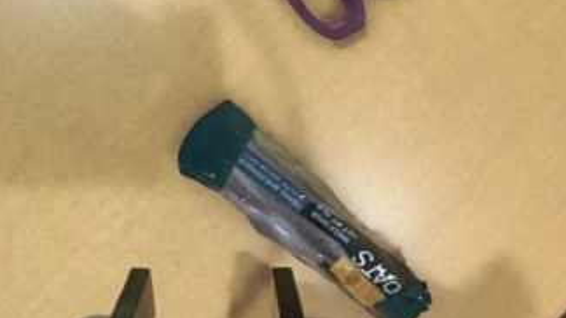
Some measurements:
Given the gripper's current pointing direction, how far ahead of the fingertips is the snack bar wrapper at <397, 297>? -> 4.9 centimetres
What's the offset between my fingertips and the surface at <34, 102>, per axis of my own frame? -> left by 9.9 centimetres; up by 6.2 centimetres; forward by 7.4 centimetres
The surface at <427, 76> within 7.7 centimetres of the fingers' ends? (yes/no) -> no
Gripper pointing at the surface at <207, 32> with under 4 centimetres of offset from its axis? (yes/no) -> no
Suppose you drive the end effector forward by 3 centimetres. Would you still come up short of the surface at <207, 32>? (yes/no) -> yes
Relative to my gripper, is the snack bar wrapper on the left or the right? -> right
